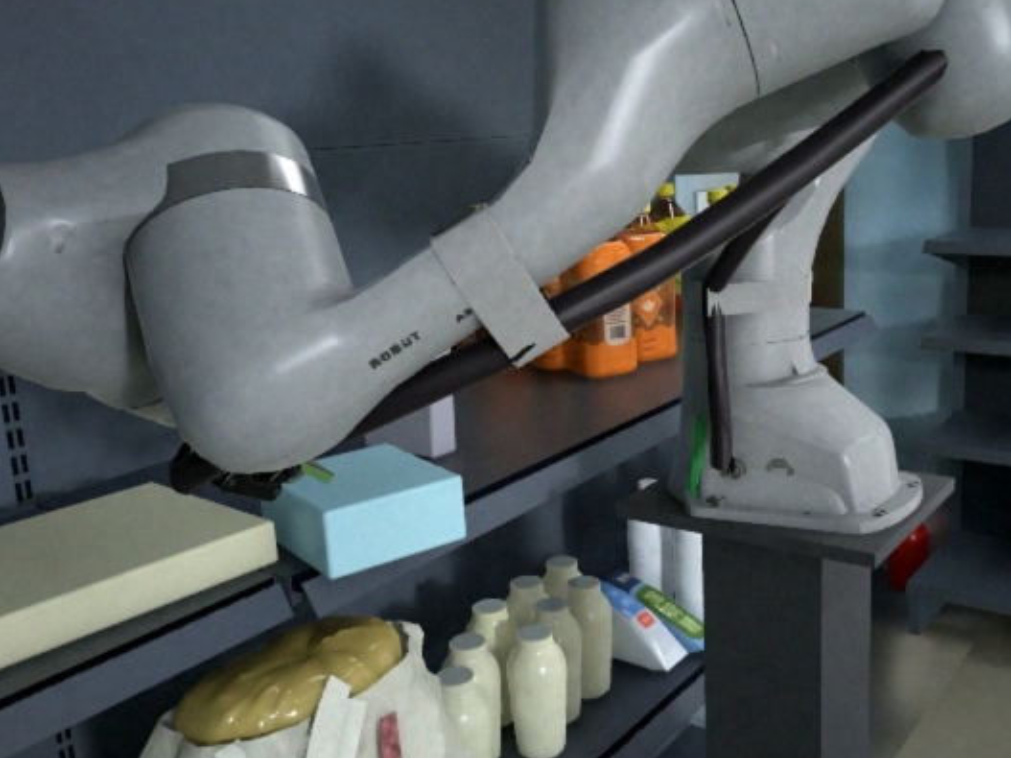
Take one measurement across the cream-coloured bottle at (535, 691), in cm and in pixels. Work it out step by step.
True size ≈ 6.2 cm
Edges: (510, 691), (565, 691)
Size in pixels = 565 − 510 = 55 px
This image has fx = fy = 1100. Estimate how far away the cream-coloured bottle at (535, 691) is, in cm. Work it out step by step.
Distance = focal length × true size ÷ size in pixels = 1100 × 6.2 ÷ 55 = 124.0 cm
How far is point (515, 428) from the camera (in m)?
1.213
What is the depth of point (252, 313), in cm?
46.5
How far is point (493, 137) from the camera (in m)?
1.538
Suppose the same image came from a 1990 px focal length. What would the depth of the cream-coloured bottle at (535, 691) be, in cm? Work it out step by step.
Distance = focal length × true size ÷ size in pixels = 1990 × 6.2 ÷ 55 = 224.3 cm
